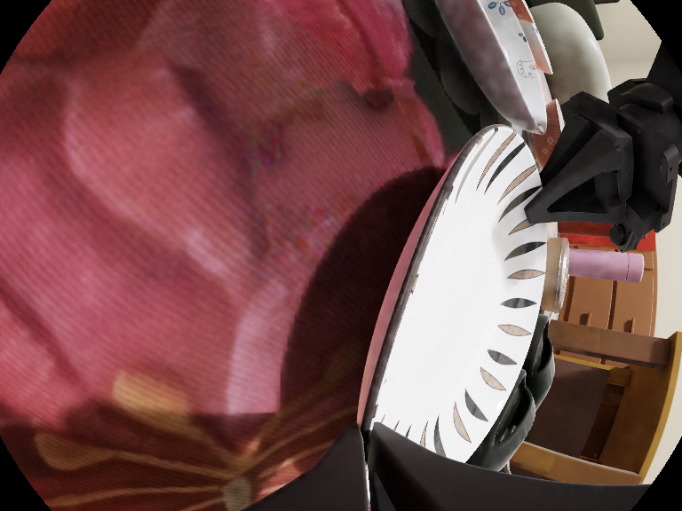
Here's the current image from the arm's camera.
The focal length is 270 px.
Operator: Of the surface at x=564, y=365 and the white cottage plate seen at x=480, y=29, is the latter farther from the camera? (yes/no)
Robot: no
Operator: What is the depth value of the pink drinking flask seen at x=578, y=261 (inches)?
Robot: Roughly 16.1 in.
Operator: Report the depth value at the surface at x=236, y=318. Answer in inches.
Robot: Looks like 2.6 in.
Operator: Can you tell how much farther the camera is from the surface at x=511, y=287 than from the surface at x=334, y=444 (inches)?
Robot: 5.0 in behind.
